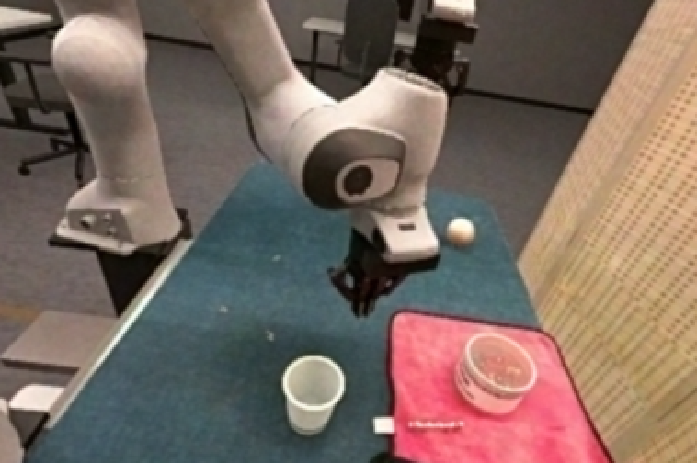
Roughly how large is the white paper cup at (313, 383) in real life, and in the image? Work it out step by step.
Real size: about 10.0 cm
Edge pixels: (313, 356), (313, 433)
Size in pixels = 433 - 356 = 77 px
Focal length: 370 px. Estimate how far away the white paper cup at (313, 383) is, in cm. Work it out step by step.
Distance from the camera = focal length * real size / size in pixels = 370 * 10.0 / 77 = 48.1 cm
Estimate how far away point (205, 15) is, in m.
0.305
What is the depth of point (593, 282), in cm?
124.9
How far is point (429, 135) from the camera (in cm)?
38.0
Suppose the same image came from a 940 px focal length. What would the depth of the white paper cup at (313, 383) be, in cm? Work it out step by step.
Distance from the camera = focal length * real size / size in pixels = 940 * 10.0 / 77 = 122.1 cm
